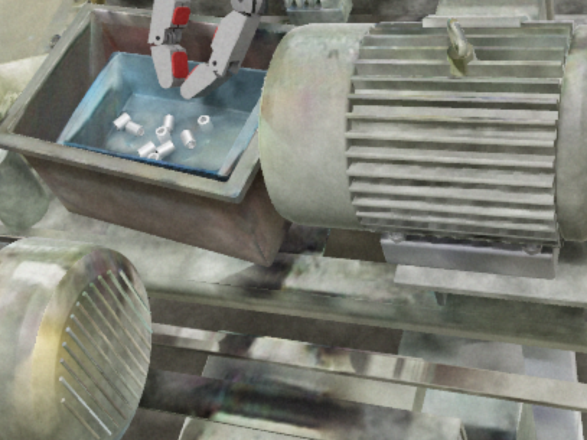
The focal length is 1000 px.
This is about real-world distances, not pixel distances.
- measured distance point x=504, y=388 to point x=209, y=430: 30.6 centimetres
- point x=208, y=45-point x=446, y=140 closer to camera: Point x=446, y=140
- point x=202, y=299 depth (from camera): 119.3 centimetres
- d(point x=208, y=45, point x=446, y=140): 46.1 centimetres
